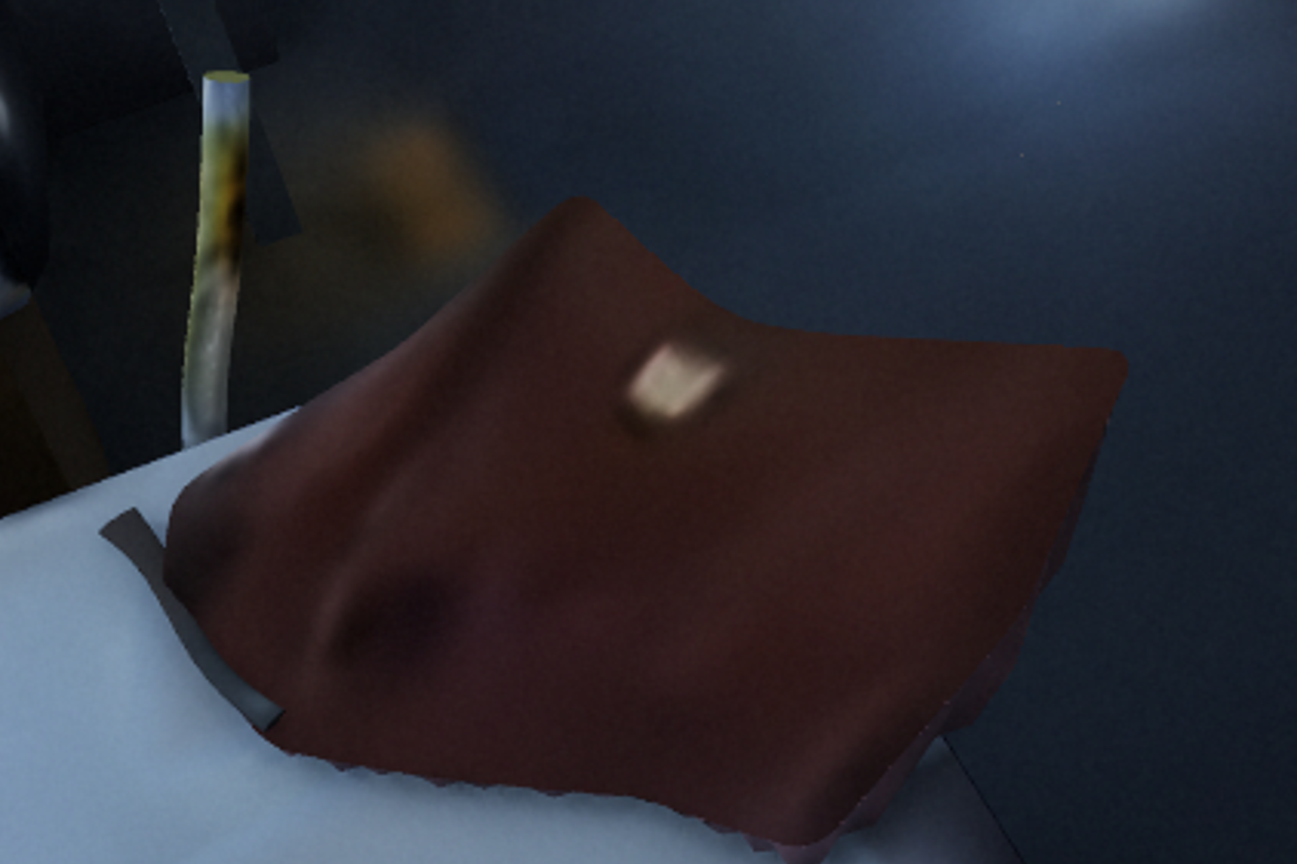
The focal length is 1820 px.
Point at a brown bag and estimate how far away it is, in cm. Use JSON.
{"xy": [665, 490], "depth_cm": 68.8}
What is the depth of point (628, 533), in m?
0.688
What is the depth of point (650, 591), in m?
0.682
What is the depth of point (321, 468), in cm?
76.3
